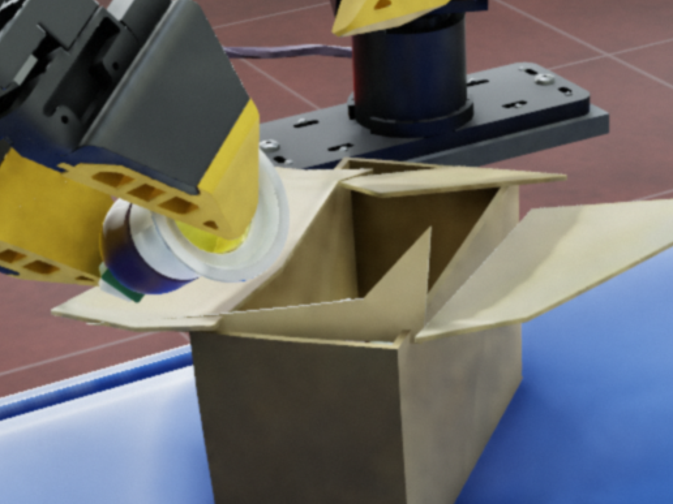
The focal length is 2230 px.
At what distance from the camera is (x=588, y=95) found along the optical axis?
4.104 feet

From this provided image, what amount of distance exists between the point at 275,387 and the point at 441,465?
3.47 inches

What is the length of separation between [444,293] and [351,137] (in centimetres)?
34.8

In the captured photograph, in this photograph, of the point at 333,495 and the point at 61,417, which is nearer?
the point at 333,495

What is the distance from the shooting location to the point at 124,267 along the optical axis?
0.687 m

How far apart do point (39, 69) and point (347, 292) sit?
39.8 cm

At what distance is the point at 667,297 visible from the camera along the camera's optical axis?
3.561 ft

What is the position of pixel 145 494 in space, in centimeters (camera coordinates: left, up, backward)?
(8.1, -10.2, -93.9)

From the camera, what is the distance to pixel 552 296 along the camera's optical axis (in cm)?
83.9

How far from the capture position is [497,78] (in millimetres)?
1281

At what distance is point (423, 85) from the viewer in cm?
119.7

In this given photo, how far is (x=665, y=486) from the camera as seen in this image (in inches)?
36.50

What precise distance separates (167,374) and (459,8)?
28.0 centimetres

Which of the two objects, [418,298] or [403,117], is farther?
[403,117]

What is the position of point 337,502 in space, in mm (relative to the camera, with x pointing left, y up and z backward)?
(0, -97, -863)

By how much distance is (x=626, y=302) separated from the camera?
108.3cm

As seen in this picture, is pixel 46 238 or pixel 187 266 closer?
pixel 187 266
